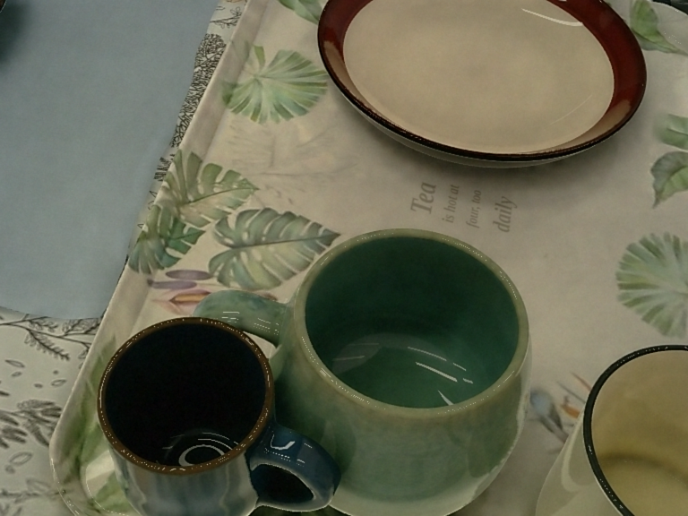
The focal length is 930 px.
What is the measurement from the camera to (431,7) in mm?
632

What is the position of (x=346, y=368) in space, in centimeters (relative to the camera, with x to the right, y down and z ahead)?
(0.1, 5.2, 44.1)

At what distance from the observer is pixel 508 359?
410 mm

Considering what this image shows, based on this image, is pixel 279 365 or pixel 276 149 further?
pixel 276 149

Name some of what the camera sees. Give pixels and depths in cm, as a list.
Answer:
- dark blue mug (164,408): 40.3 cm

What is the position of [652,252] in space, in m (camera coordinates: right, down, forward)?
(0.170, -0.003, 0.514)

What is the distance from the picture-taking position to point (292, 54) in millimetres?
600

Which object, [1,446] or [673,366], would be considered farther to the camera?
[1,446]

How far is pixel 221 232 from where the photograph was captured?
1.635 ft

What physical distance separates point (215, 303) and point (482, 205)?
0.663ft

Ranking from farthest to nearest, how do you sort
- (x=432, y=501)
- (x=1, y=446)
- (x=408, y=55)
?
(x=408, y=55)
(x=1, y=446)
(x=432, y=501)

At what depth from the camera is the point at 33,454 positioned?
0.414 metres

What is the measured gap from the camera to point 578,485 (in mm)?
344

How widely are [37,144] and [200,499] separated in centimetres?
27.5

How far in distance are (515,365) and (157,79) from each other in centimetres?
32.7

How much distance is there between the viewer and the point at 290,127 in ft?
1.821

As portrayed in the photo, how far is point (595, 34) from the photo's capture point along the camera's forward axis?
0.611 meters

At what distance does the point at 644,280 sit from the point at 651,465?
0.115 m
